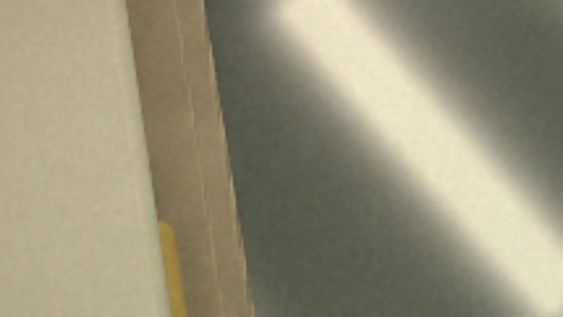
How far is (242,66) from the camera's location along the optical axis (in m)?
0.247

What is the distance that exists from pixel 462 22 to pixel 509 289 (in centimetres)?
8.7

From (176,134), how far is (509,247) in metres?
0.106

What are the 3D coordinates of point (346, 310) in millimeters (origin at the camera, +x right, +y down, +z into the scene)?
(19, 44, 231)

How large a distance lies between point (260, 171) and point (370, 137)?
0.117 feet

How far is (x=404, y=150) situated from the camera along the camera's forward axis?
246 millimetres

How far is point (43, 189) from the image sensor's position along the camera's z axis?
12.5 cm

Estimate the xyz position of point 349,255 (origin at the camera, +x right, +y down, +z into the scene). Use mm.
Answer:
(20, 29, 235)

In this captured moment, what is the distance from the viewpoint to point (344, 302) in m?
0.231

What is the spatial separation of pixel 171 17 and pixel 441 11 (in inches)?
3.50

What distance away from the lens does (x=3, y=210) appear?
123 millimetres

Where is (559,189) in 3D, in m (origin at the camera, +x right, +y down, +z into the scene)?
(0.087, 0.010, 0.248)

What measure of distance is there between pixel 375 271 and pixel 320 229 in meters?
0.020

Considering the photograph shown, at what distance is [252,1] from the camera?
253 mm

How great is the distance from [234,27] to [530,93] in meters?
0.096

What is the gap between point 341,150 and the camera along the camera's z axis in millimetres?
243

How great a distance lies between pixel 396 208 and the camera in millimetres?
241

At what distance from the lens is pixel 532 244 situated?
242mm
